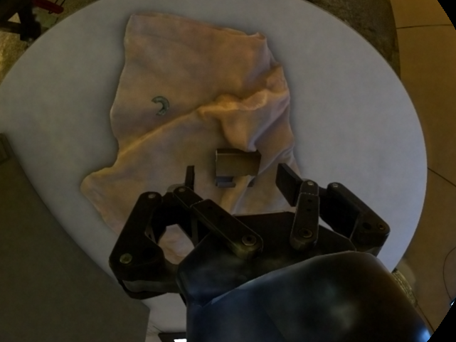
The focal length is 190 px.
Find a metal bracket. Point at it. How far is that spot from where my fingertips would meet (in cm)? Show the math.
Where the fingertips would meet: at (236, 170), depth ≈ 16.9 cm
Metal bracket: at (232, 162), depth ≈ 18.3 cm
Forward = object depth − fingertip depth = 18.3 − 16.9 = 1.4 cm
Right of the fingertips ≈ -0.2 cm
Down from the fingertips ≈ -0.7 cm
Total distance = √(forward² + right² + down²) = √(1.4² + (-0.2)² + (-0.7)²) = 1.6 cm
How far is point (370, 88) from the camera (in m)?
0.179
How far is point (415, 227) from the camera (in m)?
0.313
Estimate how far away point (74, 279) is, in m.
0.227
